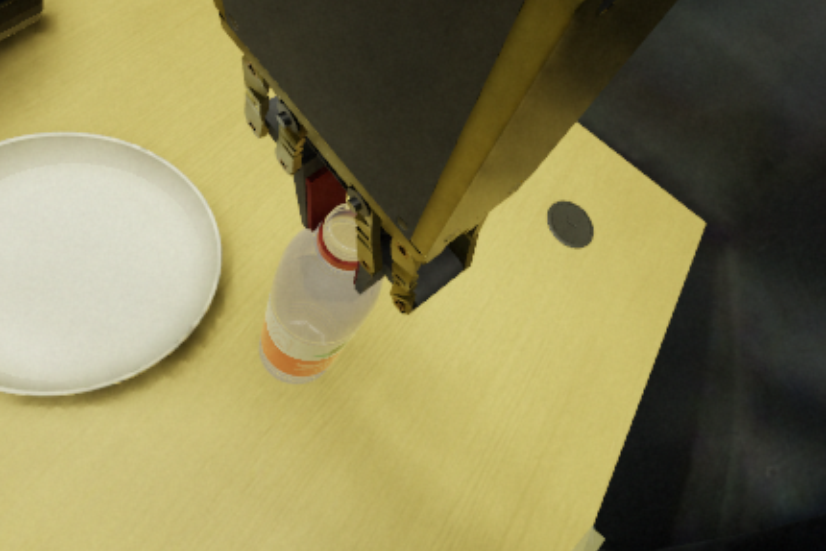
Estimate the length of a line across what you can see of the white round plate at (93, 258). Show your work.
Actual size ≈ 20.8 cm
Edge pixels: (53, 132), (53, 395)
Size in the image = 395 - 132 = 263 px
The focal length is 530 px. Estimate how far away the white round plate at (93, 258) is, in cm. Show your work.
Distance = focal length × actual size / size in the image = 530 × 20.8 / 263 = 41.9 cm
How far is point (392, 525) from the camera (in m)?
0.424
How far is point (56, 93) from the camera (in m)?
0.467
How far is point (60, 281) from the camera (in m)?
0.408
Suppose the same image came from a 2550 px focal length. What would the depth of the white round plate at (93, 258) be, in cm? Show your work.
Distance = focal length × actual size / size in the image = 2550 × 20.8 / 263 = 201.7 cm
